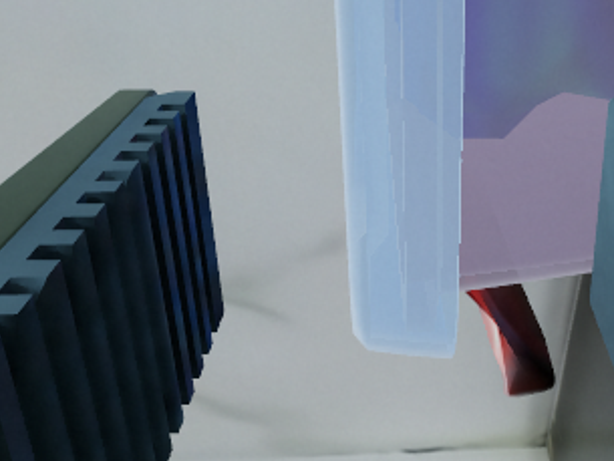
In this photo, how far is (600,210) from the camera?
0.080 m

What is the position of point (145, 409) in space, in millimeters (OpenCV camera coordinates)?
(-12, 14, 67)

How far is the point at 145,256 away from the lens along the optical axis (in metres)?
0.067

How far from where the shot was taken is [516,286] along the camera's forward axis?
0.165m

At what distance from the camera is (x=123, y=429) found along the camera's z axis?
0.199ft

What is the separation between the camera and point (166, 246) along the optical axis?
71 millimetres

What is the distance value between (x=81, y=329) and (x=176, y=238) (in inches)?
0.82

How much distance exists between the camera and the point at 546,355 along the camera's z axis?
14.3 cm

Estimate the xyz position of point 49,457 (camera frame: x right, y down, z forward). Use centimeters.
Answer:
(-1.4, 1.3, 4.9)

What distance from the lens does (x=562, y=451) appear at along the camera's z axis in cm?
41.8

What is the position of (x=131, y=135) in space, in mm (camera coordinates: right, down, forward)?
(-14, -8, 71)

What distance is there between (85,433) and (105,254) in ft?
0.038

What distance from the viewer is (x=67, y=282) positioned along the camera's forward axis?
2.12 inches

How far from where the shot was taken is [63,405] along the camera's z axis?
0.172 ft
